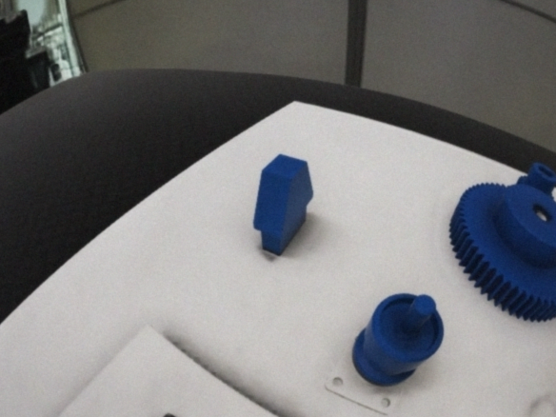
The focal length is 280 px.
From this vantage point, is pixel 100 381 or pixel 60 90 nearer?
pixel 100 381

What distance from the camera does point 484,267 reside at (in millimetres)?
70

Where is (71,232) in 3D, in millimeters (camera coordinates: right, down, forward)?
(-92, 11, 103)

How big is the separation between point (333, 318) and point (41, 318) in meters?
0.092

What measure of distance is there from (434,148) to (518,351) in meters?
0.115

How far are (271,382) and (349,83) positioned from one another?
1006 millimetres

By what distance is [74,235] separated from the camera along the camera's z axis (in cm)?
10.2

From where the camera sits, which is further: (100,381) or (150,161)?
(150,161)

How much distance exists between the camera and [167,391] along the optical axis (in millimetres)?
48

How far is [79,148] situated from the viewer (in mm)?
164

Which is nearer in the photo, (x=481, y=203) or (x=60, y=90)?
(x=481, y=203)

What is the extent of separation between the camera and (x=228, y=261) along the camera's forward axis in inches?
3.37

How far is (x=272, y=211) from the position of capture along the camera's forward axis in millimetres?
76

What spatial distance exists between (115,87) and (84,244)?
0.269 meters

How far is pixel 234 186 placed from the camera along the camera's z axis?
4.49 inches

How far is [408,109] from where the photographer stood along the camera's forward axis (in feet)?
0.648

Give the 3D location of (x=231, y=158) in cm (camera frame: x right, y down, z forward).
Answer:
(-2.2, -2.3, 13.0)

